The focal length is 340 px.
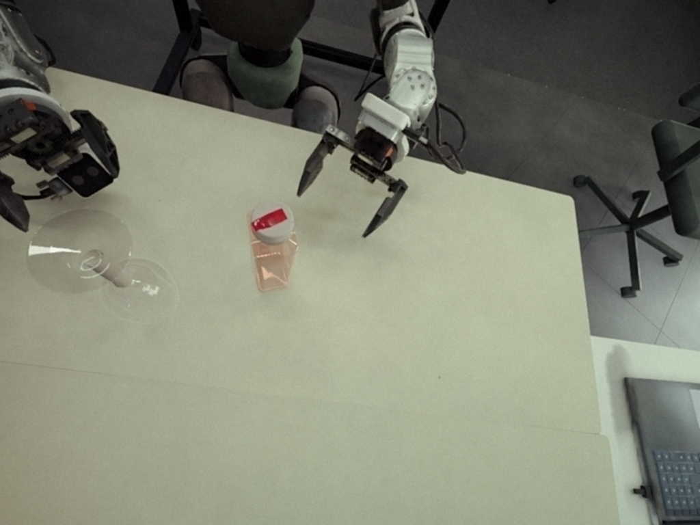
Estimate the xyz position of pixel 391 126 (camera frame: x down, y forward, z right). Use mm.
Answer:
(-129, 327, 39)

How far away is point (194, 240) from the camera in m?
0.457

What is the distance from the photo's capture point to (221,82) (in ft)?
2.167

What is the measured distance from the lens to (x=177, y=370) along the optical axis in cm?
40.4

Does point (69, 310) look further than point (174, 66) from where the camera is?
No

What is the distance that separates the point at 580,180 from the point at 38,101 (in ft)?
6.485

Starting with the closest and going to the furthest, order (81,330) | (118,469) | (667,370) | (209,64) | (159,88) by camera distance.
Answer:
(118,469), (81,330), (209,64), (667,370), (159,88)

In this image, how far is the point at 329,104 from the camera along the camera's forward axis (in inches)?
27.01

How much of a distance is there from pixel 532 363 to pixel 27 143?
0.648 meters

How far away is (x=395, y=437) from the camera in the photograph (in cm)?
43.1

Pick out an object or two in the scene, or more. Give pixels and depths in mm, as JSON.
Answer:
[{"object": "chair", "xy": [685, 183], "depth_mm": 1187}, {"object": "white bottle cap", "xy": [263, 222], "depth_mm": 310}, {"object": "clear wine glass", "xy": [148, 288], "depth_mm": 345}]

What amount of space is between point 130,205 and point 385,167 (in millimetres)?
336

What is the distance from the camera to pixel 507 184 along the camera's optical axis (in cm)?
60.6

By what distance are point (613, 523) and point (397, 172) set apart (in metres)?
0.572

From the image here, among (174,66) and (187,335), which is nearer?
(187,335)

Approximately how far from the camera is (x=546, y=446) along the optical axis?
0.469 m

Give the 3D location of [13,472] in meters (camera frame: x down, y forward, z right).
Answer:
(0.209, 0.344, -0.337)

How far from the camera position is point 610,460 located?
482 mm
